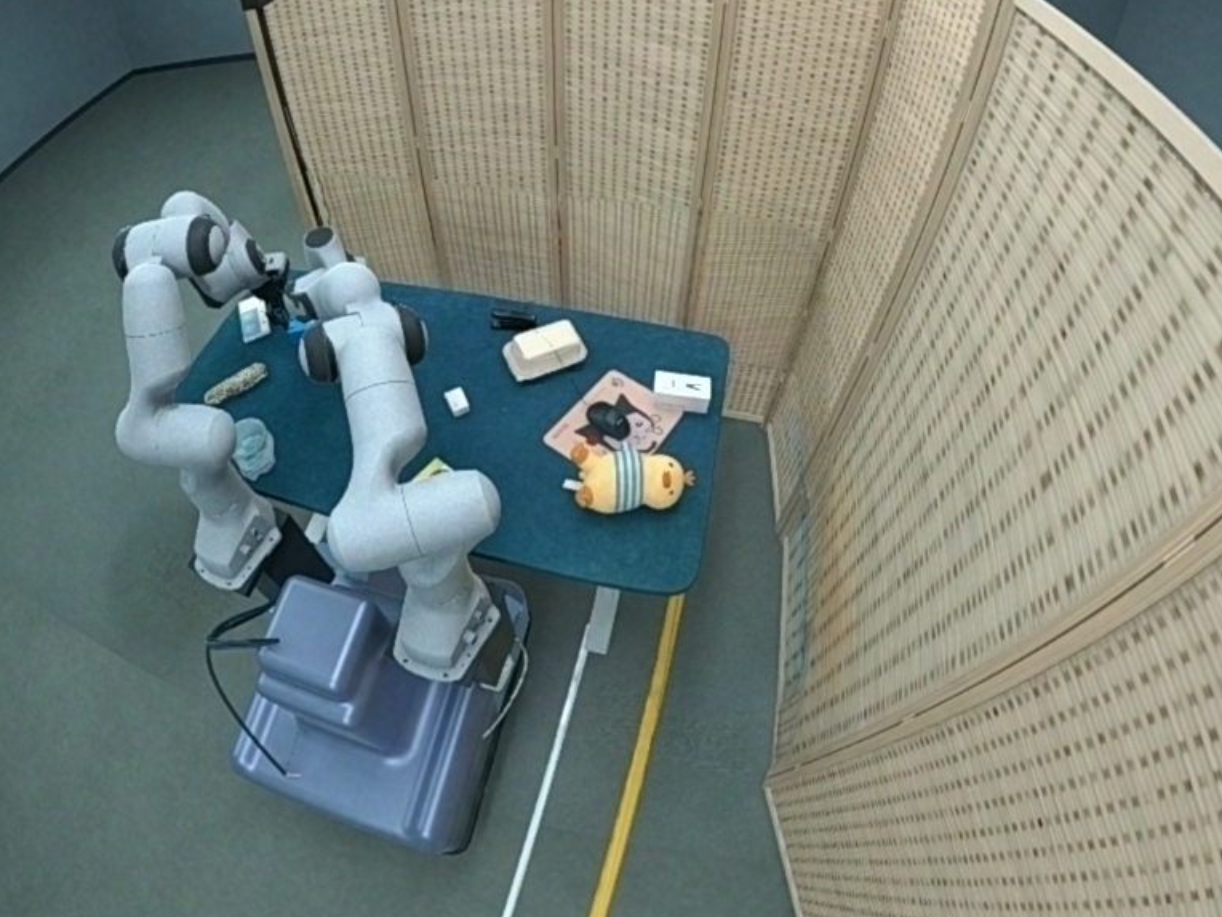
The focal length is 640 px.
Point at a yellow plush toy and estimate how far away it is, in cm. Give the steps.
Location: (630, 476)
Endpoints: (579, 476), (689, 476)
Size in pixels = 689 - 579 = 110 px
Physical size ≈ 22.4 cm
Depth = focal length · physical size / size in pixels = 640 · 22.4 / 110 = 130.3 cm
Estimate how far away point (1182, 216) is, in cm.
40.9
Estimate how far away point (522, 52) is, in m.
1.643
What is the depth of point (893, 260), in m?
1.228
